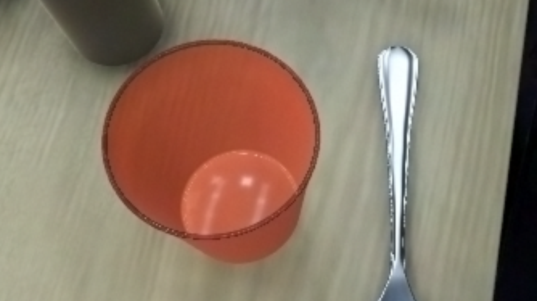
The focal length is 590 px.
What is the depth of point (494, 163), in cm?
29.3
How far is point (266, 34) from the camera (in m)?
0.308
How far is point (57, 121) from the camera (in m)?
0.290
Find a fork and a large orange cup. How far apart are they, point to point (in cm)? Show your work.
Fork: pixel (396, 87), depth ≈ 29.9 cm
Large orange cup: pixel (217, 153), depth ≈ 28.7 cm
Offset across the image ≈ 9.4 cm
Depth offset = 29.9 - 28.7 = 1.2 cm
Total distance = √(offset across the image² + depth offset²) = √(9.4² + 1.2²) = 9.5 cm
